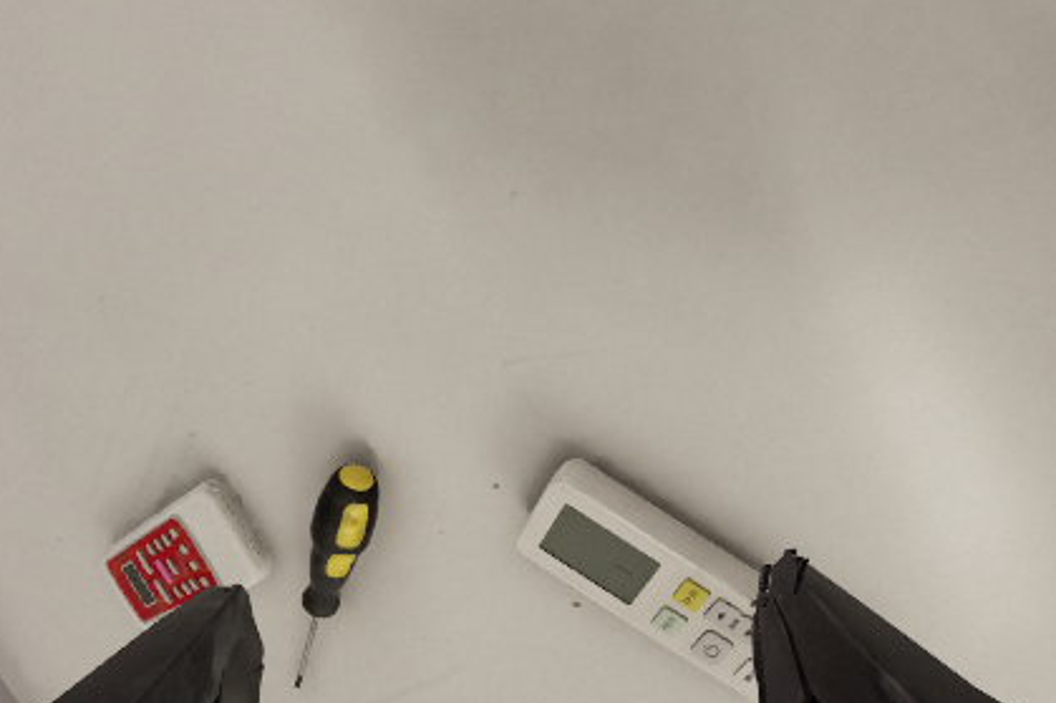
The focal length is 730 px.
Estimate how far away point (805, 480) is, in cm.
22.1
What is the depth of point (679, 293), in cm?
21.9
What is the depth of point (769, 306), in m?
0.208
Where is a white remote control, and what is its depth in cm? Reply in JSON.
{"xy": [633, 565], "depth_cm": 23.6}
